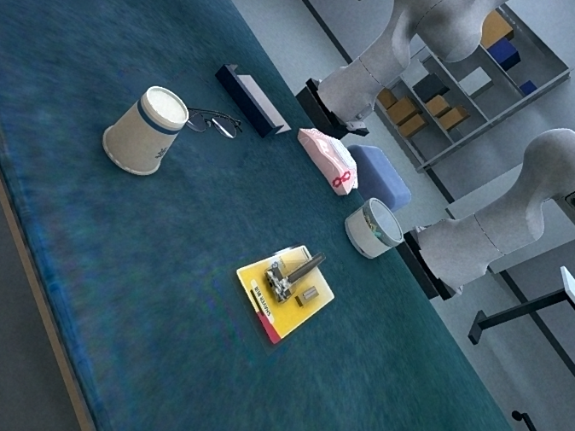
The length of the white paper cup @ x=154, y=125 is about 0.10 m.
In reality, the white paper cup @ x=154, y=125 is 0.06 m wide.
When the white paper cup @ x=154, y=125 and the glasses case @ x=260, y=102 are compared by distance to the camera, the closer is the white paper cup.
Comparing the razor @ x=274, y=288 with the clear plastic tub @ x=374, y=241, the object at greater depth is the clear plastic tub.
